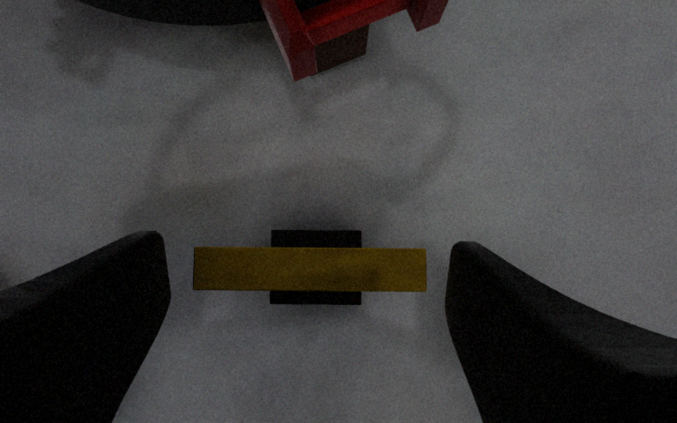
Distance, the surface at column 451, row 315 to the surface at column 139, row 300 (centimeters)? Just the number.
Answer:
7.4
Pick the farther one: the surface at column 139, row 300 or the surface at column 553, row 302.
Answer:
surface at column 139, row 300
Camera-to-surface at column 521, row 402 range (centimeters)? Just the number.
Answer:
7.8
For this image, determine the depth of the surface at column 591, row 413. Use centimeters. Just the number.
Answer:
5.6
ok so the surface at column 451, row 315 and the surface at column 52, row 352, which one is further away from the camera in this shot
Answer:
surface at column 451, row 315
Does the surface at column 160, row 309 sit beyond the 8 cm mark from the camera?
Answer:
Yep
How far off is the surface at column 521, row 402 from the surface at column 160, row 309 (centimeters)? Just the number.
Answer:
8.5
